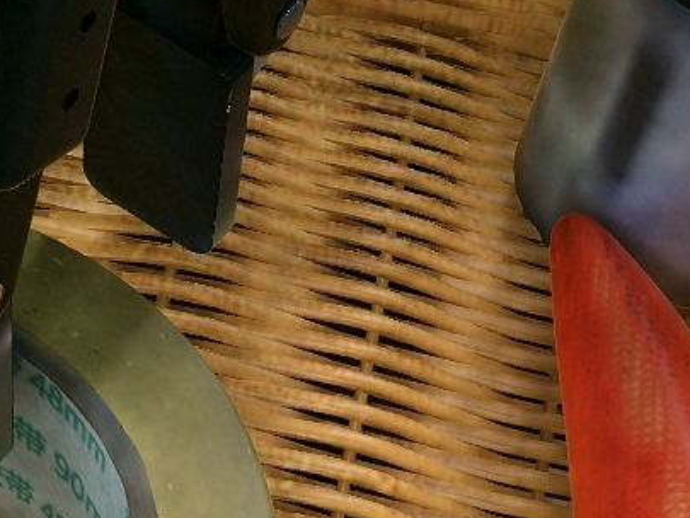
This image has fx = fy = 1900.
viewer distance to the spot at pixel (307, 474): 12.0 inches
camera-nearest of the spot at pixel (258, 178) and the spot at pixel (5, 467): the spot at pixel (5, 467)
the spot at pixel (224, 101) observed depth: 9.3 inches
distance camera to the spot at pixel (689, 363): 11.3 inches
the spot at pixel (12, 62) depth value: 6.8 inches
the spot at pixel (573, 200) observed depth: 12.3 inches
